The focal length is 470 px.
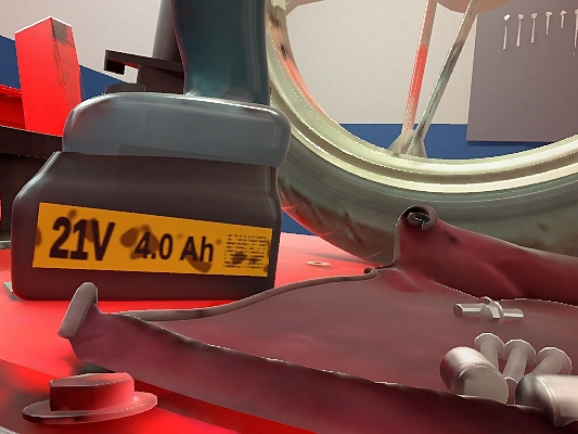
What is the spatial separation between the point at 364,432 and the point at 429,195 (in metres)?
0.30

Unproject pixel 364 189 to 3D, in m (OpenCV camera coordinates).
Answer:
(0.063, -0.023, 0.390)

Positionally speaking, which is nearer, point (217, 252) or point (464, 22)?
point (217, 252)

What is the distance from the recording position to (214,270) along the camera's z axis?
19.6cm

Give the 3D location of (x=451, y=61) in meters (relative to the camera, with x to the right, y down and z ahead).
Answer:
(0.136, -0.131, 0.392)

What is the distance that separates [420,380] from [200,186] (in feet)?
0.38

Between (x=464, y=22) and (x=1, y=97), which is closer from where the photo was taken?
(x=464, y=22)

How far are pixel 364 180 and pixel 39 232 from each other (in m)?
0.28

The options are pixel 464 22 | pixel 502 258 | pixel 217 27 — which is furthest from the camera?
pixel 464 22

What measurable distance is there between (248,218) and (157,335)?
8.6cm

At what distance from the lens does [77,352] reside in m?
0.12

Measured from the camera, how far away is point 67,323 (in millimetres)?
117

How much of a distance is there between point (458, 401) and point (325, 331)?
0.07m

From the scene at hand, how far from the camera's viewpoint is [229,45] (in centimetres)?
21.3

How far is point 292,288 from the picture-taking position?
0.22 metres

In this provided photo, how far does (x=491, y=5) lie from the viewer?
415mm

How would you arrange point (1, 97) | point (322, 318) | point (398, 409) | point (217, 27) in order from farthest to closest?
point (1, 97) → point (217, 27) → point (322, 318) → point (398, 409)

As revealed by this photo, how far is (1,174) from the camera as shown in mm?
293

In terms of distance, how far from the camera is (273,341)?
144 mm

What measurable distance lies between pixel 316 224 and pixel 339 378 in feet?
1.05

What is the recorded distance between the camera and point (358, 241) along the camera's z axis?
0.39 metres

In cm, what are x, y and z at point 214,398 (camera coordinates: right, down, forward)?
(-1.6, 3.8, 9.7)

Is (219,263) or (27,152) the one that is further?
(27,152)
